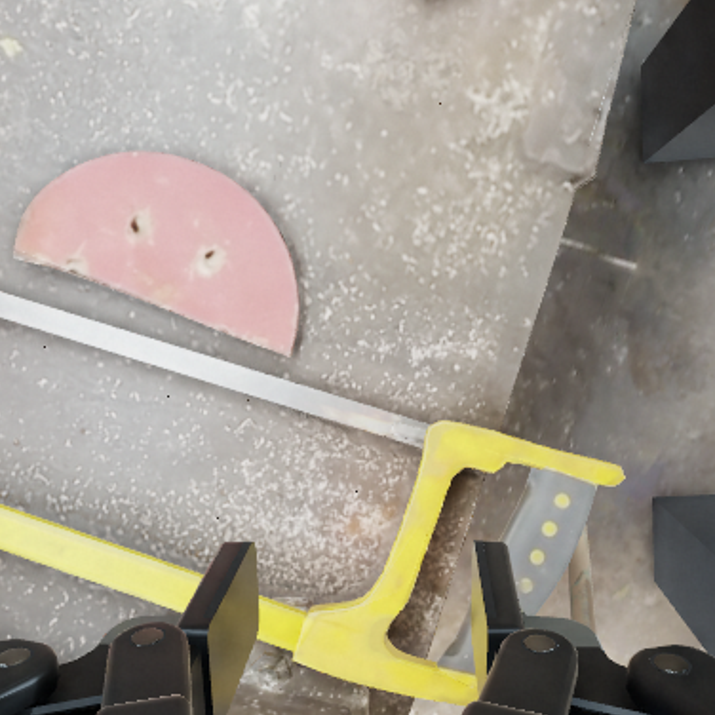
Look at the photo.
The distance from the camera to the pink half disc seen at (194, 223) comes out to 386 mm.
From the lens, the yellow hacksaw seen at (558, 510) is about 351 mm away.
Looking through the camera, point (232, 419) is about 396 mm away.
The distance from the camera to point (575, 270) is 1111 mm.
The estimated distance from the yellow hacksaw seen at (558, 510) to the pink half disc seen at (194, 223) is 224 mm.
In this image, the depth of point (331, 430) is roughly 390 mm.
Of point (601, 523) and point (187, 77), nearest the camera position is point (187, 77).
